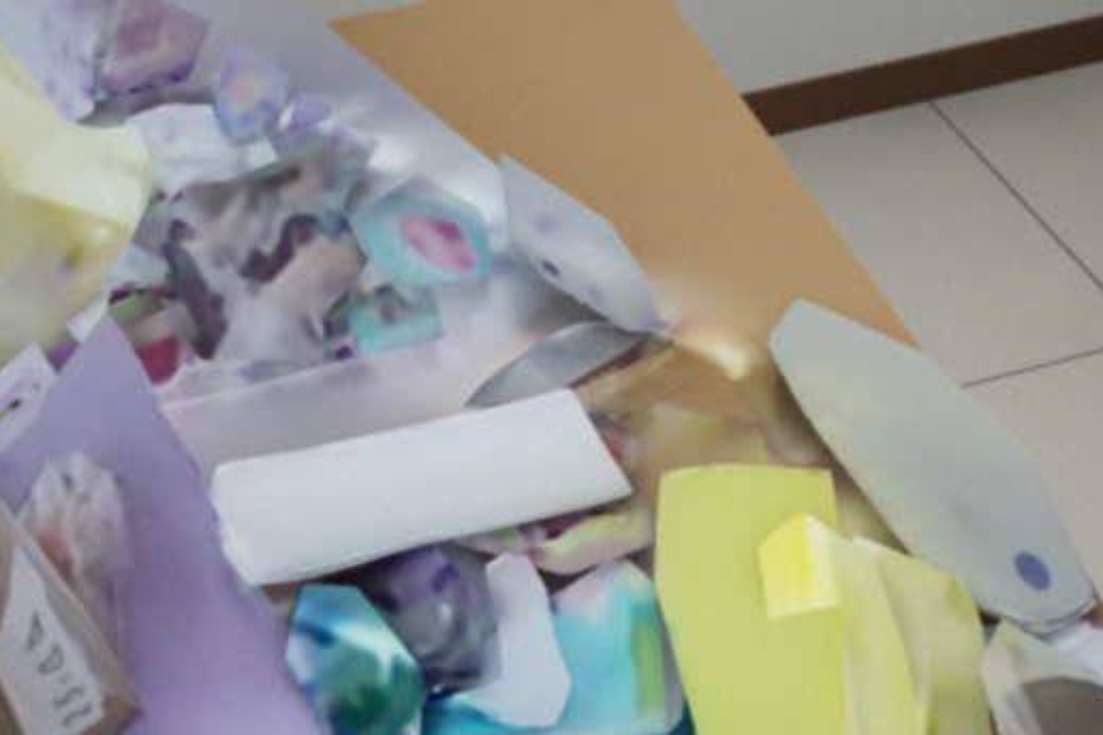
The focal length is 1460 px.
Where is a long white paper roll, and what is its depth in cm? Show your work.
Pixel: (407, 501)
Edge pixels: (226, 529), (606, 447)
Apparent size = sqrt((606 - 226)^2 + (529 - 447)^2) = 389 px
Actual size ≈ 15.5 cm
Depth = focal length * actual size / apparent size = 1460 * 15.5 / 389 = 58.2 cm
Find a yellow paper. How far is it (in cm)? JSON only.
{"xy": [879, 678], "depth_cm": 51.8}
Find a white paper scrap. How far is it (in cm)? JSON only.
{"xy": [537, 684], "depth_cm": 52.1}
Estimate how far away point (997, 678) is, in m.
0.496
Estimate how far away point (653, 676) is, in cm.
52.8
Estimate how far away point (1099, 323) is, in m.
1.849
